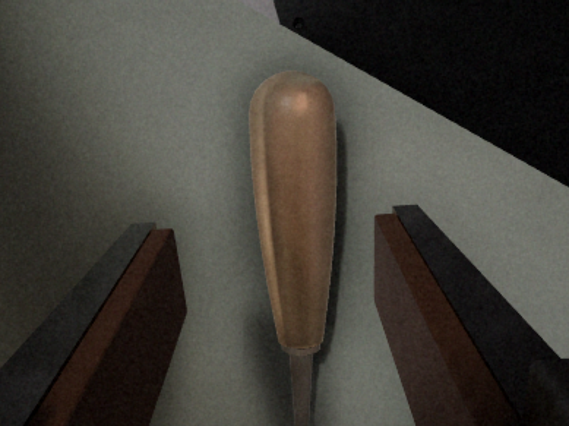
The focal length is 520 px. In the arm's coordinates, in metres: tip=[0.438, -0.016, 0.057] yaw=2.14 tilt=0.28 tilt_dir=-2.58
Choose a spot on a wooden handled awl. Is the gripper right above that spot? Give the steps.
Wooden handled awl: at (302, 174)
Where the gripper would land: (280, 244)
Offset right in the image: about 0.006 m
Offset up in the image: about 0.014 m
Image right, in the arm's axes = (cos(yaw), sin(yaw)) = (cos(2.14), sin(2.14)) = (-0.539, 0.842)
Image up, in the arm's axes = (-sin(yaw), cos(yaw)) = (-0.842, -0.539)
Move = offset right * image right + offset up * image up = 0.006 * (-0.539, 0.842) + 0.014 * (-0.842, -0.539) = (-0.015, -0.002) m
New position = tip + move = (0.438, -0.016) + (-0.015, -0.002) = (0.423, -0.018) m
Distance to move = sqrt((-0.015)^2 + (-0.002)^2) = 0.015 m
Lined up (within 0.02 m)? 0.015 < 0.02, so yes
